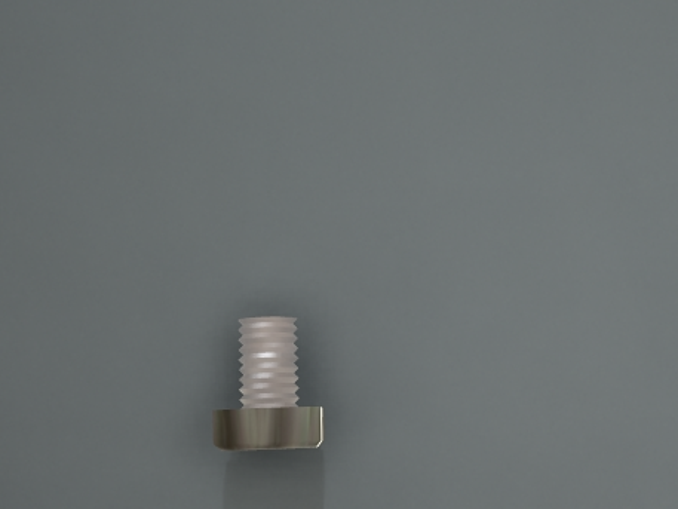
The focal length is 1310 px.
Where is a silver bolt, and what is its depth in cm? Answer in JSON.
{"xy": [272, 352], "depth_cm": 12.9}
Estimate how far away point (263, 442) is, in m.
0.125
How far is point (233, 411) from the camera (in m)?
0.127
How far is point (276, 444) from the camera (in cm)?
12.6
